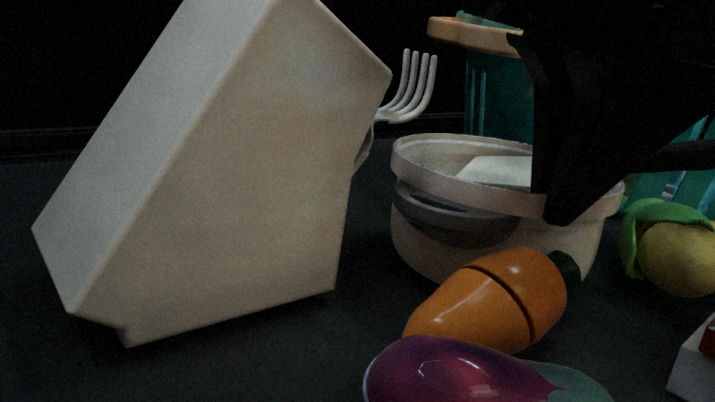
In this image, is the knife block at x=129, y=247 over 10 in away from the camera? No
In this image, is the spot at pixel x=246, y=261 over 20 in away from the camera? No
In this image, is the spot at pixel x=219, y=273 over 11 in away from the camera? No
